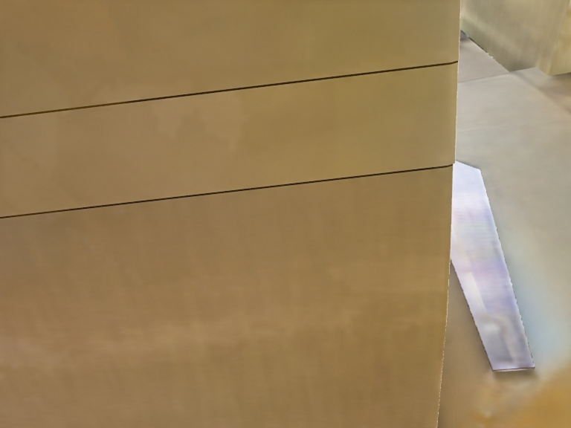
- Camera distance of the point at (355, 241)?
- 9.5 cm or so.
- Tell me if the point at (37, 319) is farther away than the point at (198, 47). True or false?
- True.
- From where the camera is, is the point at (64, 220) the more distant one compared to the point at (517, 351)? True or false?
- False.
- Depth of the point at (201, 92) from the viewer?
- Approximately 8.1 cm.
- Tell me the distance from the camera to the point at (204, 53).
- Depth: 7.8 cm.
- Give me the direct distance from the point at (201, 92) to the point at (204, 53).
- 0.5 cm
